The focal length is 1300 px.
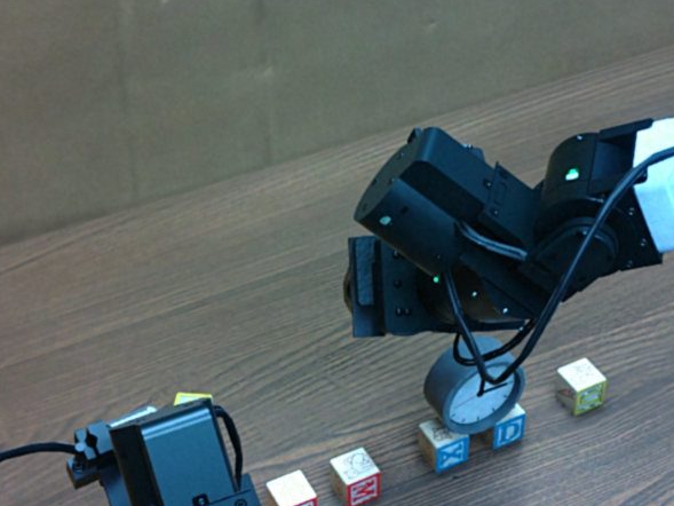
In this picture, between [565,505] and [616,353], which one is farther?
[616,353]

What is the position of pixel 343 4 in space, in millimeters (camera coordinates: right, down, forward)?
(7, -250, 1307)

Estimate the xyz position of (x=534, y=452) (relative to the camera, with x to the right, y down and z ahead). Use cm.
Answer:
(16.2, 16.3, 106.3)

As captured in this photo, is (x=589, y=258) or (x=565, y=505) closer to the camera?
(x=589, y=258)

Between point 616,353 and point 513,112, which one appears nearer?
point 616,353

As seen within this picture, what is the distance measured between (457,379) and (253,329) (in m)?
0.26

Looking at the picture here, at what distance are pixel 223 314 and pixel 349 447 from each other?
0.20 m

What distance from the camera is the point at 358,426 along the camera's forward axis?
3.574 feet

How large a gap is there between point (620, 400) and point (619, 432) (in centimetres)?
3.8

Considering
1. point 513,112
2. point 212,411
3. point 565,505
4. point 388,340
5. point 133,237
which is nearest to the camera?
point 212,411

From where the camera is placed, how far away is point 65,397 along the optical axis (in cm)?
112.2

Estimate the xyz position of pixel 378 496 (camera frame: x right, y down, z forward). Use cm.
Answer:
(3.3, 19.2, 102.7)

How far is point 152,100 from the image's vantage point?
126.8 cm

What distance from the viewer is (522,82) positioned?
58.42 inches

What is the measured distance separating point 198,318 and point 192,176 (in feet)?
0.67

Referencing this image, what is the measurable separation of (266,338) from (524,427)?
0.25 meters

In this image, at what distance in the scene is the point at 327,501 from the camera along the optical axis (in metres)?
1.03

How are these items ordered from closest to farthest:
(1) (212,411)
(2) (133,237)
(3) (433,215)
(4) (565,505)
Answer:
(1) (212,411) < (3) (433,215) < (4) (565,505) < (2) (133,237)

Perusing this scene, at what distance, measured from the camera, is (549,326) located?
118.1 cm

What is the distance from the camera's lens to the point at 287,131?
136.7 cm

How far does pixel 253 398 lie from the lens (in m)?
1.12

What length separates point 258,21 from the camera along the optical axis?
127.2 cm

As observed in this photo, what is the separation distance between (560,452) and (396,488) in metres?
0.14
